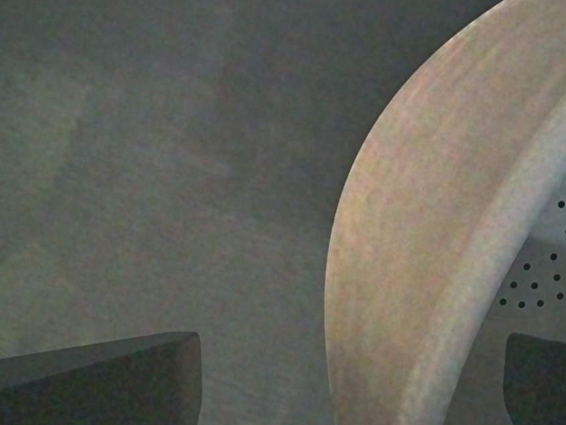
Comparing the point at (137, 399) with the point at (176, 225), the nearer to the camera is the point at (137, 399).
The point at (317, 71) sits 0.149 metres from the camera.
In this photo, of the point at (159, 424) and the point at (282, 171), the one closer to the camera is the point at (159, 424).
